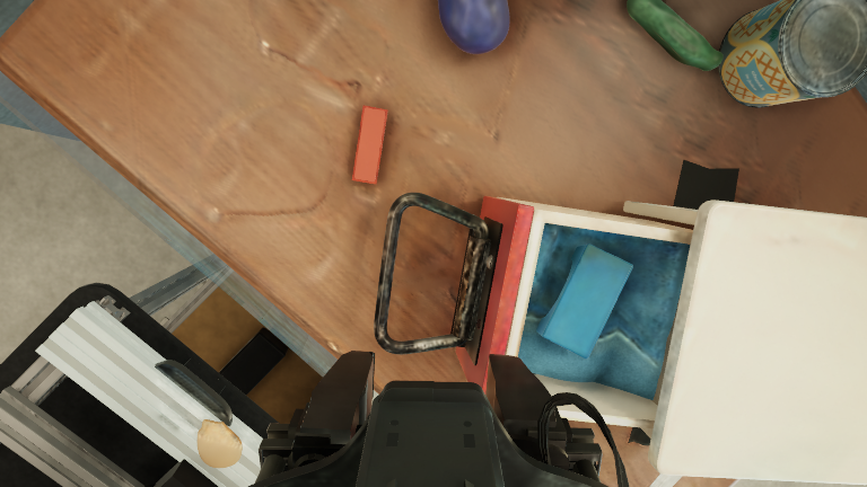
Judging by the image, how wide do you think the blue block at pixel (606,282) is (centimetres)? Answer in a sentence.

Measured across, the blue block at pixel (606,282) comes to 2.9 centimetres.

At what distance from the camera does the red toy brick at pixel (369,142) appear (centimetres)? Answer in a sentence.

The estimated depth of the red toy brick at pixel (369,142) from the camera is 30.5 centimetres.

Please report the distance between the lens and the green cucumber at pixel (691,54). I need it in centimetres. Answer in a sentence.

The distance from the camera to the green cucumber at pixel (691,54) is 31.3 centimetres.

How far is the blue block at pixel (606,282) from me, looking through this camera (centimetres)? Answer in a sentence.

The camera is separated from the blue block at pixel (606,282) by 27.1 centimetres.

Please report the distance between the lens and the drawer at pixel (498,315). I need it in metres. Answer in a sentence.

In camera coordinates, the drawer at pixel (498,315) has a depth of 0.255 metres.

